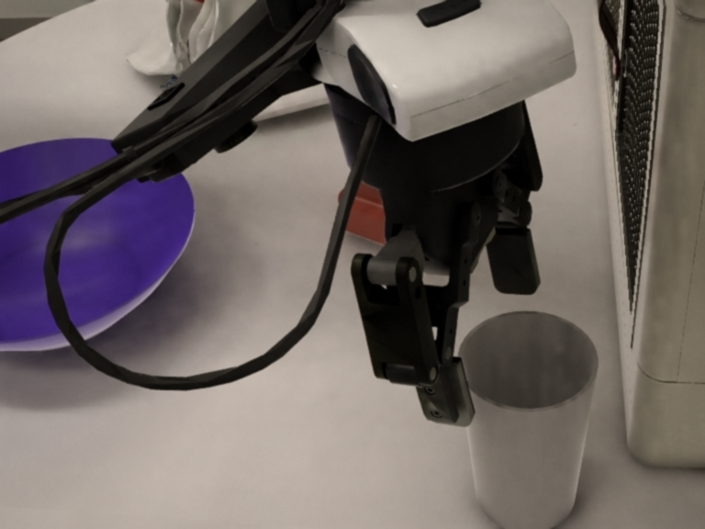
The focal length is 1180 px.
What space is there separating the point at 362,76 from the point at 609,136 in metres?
0.42

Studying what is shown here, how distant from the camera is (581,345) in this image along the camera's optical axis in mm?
569

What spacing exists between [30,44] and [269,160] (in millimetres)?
299

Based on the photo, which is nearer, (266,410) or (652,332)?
(652,332)

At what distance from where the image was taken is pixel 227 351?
724 millimetres

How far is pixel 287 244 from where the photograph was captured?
0.80 m

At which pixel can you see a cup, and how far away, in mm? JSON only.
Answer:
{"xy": [515, 489], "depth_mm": 577}

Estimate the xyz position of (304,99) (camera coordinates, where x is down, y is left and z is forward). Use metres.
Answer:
(-0.124, 0.036, 0.889)

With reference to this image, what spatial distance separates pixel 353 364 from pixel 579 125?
0.28m

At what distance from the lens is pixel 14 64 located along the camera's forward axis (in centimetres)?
101.2

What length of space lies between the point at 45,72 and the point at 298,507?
1.718ft

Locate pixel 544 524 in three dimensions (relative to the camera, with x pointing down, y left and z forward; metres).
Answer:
(0.132, -0.098, 0.599)

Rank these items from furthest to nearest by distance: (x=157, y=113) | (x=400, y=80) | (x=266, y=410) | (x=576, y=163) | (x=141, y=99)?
(x=141, y=99) > (x=576, y=163) > (x=266, y=410) > (x=157, y=113) > (x=400, y=80)

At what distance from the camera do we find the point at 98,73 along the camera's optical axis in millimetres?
987

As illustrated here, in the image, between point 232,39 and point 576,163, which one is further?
point 576,163

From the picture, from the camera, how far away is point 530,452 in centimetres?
55.3

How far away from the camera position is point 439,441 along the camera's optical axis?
2.148 ft

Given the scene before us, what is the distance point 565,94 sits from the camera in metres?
0.90
